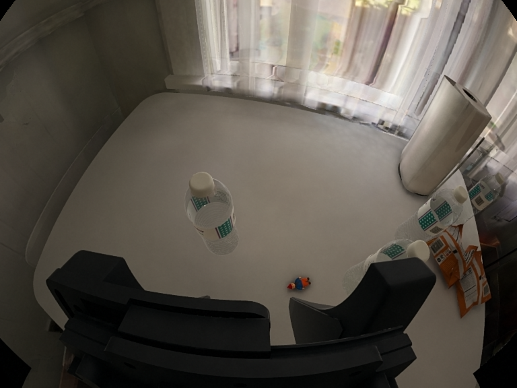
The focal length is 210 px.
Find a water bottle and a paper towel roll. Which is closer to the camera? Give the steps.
Water bottle: pixel (215, 227), depth ~ 26.5 cm
Paper towel roll: pixel (429, 143), depth ~ 35.9 cm
Comparison: 26.5 < 35.9
Answer: water bottle
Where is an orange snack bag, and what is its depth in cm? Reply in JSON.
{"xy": [456, 265], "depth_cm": 31.7}
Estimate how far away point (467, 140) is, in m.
0.284
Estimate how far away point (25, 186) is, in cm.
46.7
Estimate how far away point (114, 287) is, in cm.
3.7
